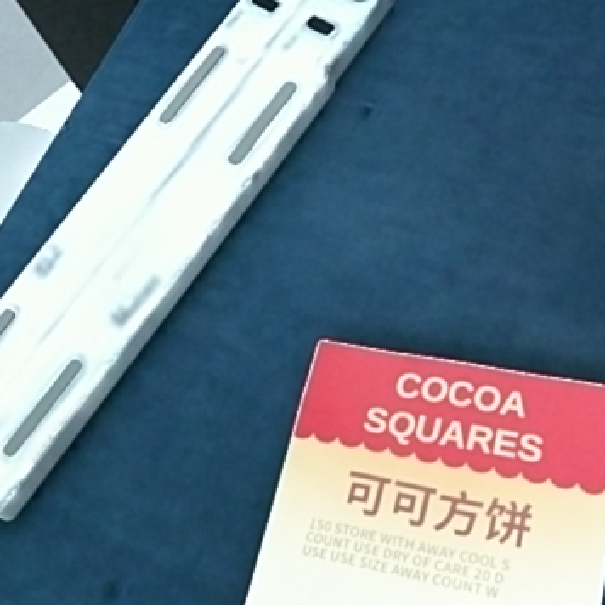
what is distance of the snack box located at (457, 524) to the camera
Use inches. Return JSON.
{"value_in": 11.1}
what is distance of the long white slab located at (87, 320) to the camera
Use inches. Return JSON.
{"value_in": 15.0}
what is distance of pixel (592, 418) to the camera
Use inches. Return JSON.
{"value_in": 11.3}
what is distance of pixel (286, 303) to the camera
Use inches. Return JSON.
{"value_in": 15.1}
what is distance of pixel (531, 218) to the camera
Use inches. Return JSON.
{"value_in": 14.7}
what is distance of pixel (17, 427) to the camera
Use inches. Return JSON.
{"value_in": 14.5}
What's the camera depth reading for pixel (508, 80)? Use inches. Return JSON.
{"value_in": 15.9}
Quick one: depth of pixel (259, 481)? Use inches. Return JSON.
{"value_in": 13.9}
